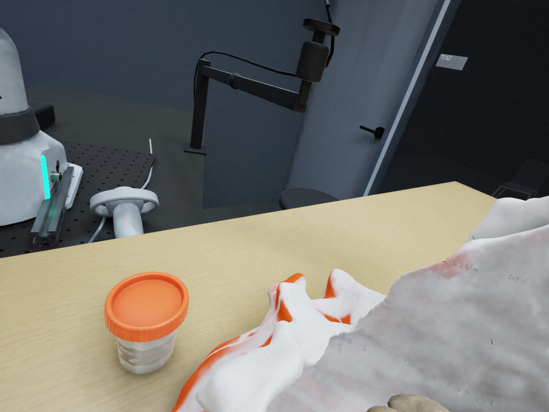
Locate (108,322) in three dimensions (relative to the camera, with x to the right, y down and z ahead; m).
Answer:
(-0.100, 0.070, 0.165)

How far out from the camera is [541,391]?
0.160m

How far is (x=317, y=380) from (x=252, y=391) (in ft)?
0.493

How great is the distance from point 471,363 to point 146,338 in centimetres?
19.9

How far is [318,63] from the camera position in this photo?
1.073ft

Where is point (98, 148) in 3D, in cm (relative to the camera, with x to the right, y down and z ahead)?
(-41.2, -13.5, 64.7)

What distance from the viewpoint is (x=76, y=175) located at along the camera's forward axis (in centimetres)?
50.1

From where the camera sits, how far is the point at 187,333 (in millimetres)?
225

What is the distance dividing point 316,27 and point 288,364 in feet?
1.093

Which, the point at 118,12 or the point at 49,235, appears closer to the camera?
the point at 49,235

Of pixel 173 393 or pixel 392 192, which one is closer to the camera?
pixel 173 393

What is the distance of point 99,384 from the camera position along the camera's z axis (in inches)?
7.05

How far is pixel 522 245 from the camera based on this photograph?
0.134 m

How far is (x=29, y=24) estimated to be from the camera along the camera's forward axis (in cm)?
124.7

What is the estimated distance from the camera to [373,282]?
341 millimetres

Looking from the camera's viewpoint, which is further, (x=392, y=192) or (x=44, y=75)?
(x=44, y=75)

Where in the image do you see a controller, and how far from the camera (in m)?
(121, 203), 0.401 m

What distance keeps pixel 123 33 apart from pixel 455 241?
1.777 meters
